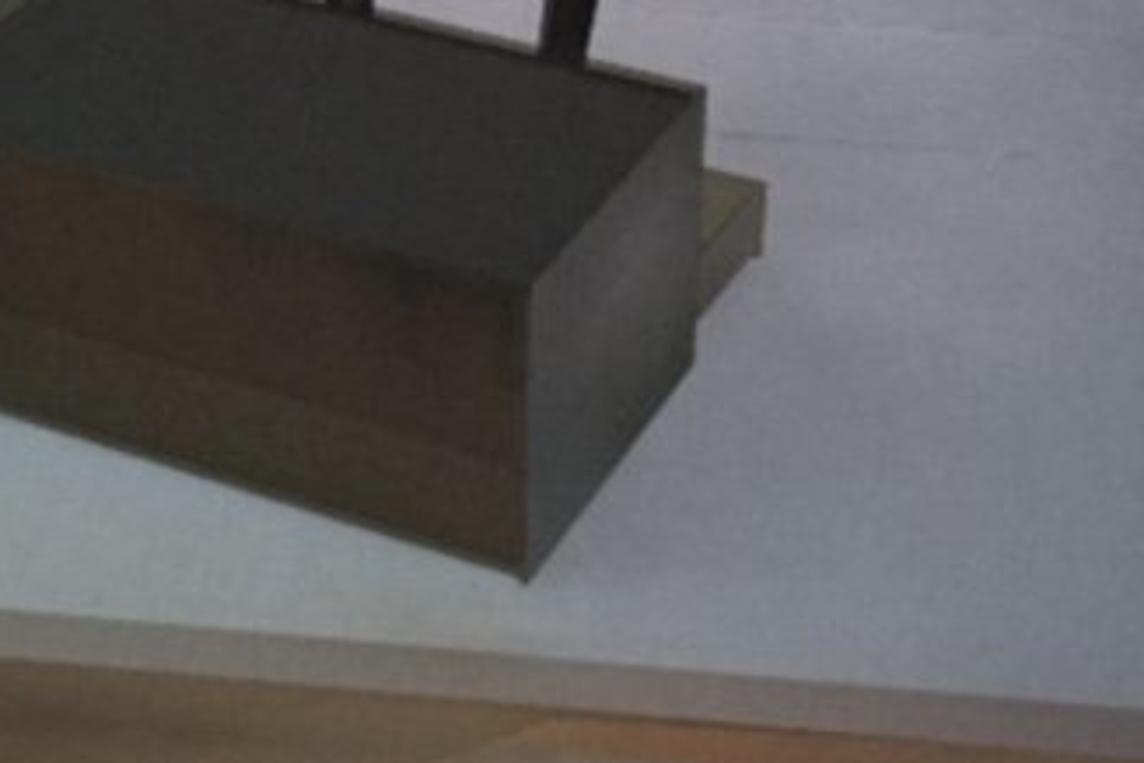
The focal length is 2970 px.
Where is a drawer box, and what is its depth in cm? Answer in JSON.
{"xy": [376, 222], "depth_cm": 85.3}
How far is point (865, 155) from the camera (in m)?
1.085
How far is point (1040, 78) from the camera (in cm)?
113.5
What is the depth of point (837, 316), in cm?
99.3
